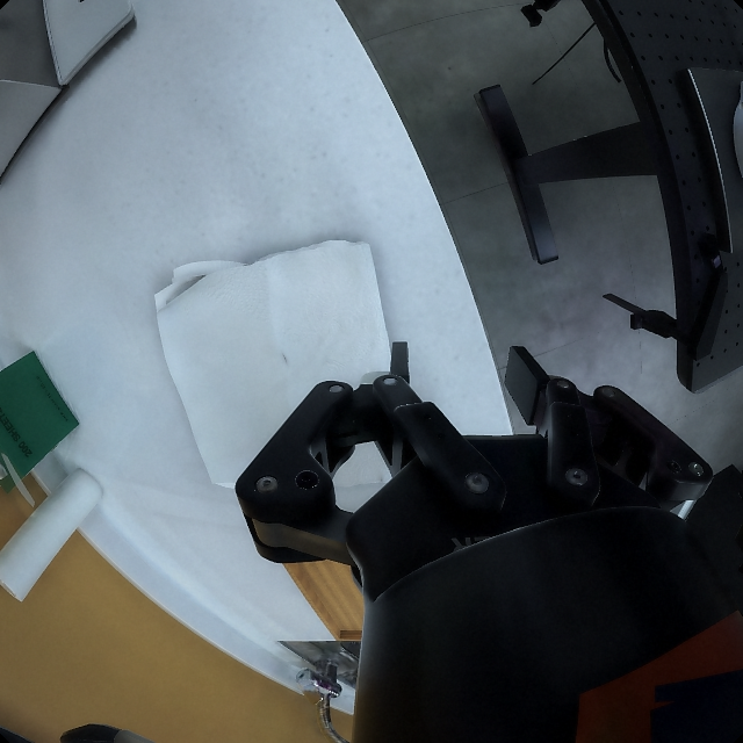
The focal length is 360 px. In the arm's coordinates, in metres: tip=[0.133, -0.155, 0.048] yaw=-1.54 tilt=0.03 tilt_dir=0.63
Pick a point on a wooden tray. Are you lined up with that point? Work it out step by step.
Wooden tray: pixel (312, 600)
Spot straight below the gripper: (437, 305)
Gap right in the image ≈ -0.131 m
Gap up in the image ≈ -0.394 m
Image right, in the arm's axes = (cos(yaw), sin(yaw)) = (cos(-1.54), sin(-1.54)) = (0.031, -1.000)
Image up, in the arm's axes = (-sin(yaw), cos(yaw)) = (1.000, 0.031)
Move = gap right × image right + gap up × image up = -0.131 × (0.031, -1.000) + (-0.394) × (1.000, 0.031) = (-0.398, 0.119) m
Goal = tip + move = (0.133, -0.155) + (-0.398, 0.119) = (-0.265, -0.036) m
Distance to move = √((-0.398)² + 0.119²) = 0.415 m
Lined up (within 0.02 m)? 0.415 ≥ 0.02, so no
